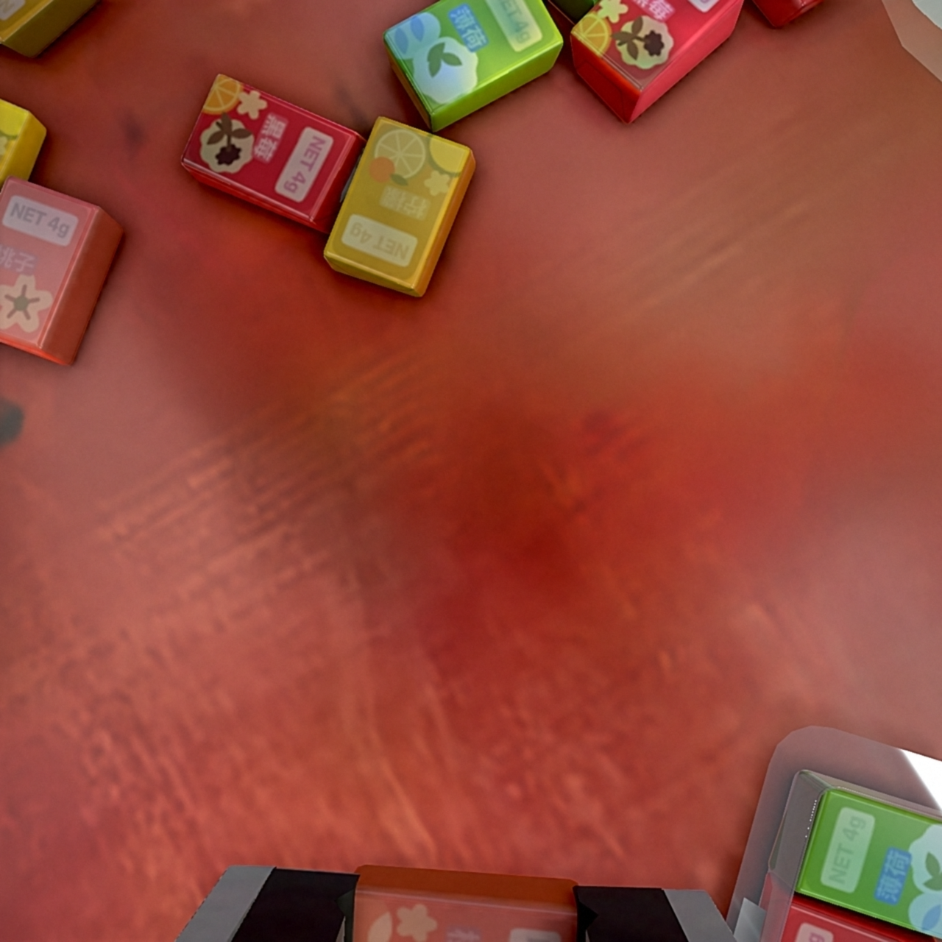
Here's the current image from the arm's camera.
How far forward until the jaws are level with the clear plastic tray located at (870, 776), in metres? 0.019
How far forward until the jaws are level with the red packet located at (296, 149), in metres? 0.024
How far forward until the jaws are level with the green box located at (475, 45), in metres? 0.023
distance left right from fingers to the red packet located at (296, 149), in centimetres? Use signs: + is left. 2.8
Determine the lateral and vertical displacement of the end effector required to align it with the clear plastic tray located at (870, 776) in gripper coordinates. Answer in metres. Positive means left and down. [-0.058, -0.011]
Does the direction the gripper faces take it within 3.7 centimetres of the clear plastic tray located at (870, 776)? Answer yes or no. No
